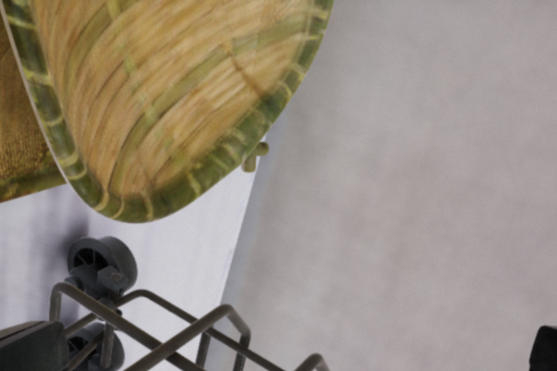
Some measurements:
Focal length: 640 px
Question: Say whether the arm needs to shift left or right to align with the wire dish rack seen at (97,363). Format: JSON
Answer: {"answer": "left"}

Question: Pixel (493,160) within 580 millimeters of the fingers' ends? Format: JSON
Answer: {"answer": true}

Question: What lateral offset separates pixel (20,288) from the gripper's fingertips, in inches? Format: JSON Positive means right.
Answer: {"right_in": -4.6}

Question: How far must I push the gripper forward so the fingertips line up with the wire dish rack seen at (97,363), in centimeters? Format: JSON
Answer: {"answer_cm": 10.8}

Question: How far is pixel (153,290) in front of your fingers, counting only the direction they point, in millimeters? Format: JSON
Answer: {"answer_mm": 192}

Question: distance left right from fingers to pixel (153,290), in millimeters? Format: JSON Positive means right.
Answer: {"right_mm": -73}

